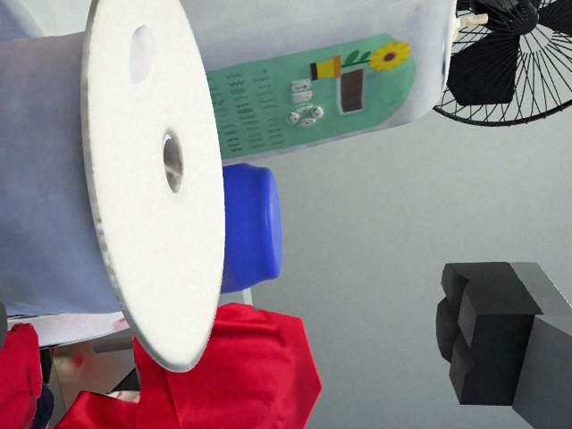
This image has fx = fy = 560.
Is the gap between the camera and the spot at pixel (199, 108) smaller than 3.2in? (yes/no)
no
Where along the depth axis is the spot at pixel (214, 216), counting from the camera in inches? Number only.
8.3
Give me the depth of the spot at pixel (291, 66). [inches] Number only.
13.1
Which of the spot at pixel (185, 243) or the spot at pixel (34, 64) is the shorter distance from the camera?
spot at pixel (34, 64)
The spot at pixel (163, 186) is it farther from camera than the spot at pixel (138, 224)? (yes/no)
yes
how far away is the spot at pixel (185, 243) from the spot at pixel (214, 216)
[inches] Number only.
1.5
What distance separates the spot at pixel (291, 66) from the spot at pixel (34, 64) in inches? Number only.
8.2
